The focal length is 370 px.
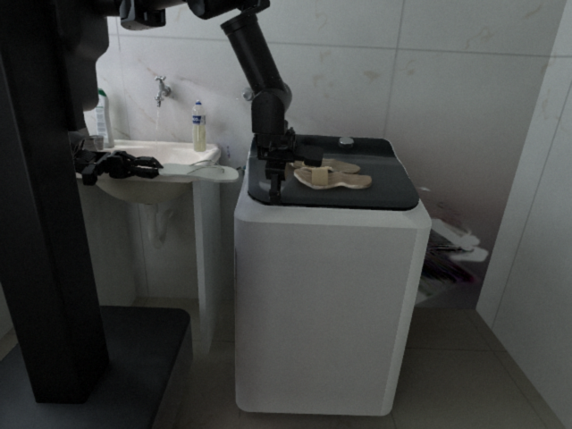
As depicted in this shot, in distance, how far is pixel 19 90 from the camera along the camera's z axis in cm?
77.1

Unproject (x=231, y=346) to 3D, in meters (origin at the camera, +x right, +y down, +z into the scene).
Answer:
(-0.263, 0.631, 1.773)

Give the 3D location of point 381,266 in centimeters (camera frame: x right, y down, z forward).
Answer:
(30.0, 16.5, 116.6)

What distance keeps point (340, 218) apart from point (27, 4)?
2.972 ft

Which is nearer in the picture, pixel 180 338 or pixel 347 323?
pixel 347 323

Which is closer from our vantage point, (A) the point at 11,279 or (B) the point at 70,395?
(A) the point at 11,279

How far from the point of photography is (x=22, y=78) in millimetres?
780

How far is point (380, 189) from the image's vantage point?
119.7 centimetres

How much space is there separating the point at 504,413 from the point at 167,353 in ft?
4.431

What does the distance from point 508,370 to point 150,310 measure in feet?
5.329

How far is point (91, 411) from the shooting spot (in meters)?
1.078

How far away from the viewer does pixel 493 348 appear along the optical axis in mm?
1844

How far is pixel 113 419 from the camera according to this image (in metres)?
1.058

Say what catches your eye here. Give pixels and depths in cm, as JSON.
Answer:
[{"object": "flip flop", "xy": [232, 176], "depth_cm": 123.5}, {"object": "washing machine", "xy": [316, 342], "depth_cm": 128.2}, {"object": "beige sandal", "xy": [332, 179], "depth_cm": 120.8}, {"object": "clear bottle", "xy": [200, 119], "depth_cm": 163.7}]

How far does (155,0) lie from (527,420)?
1.929 metres

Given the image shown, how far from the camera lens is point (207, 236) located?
5.211 ft

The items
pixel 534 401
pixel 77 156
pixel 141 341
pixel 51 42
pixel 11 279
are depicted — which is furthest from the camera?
pixel 534 401

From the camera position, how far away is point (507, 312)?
184.1 cm
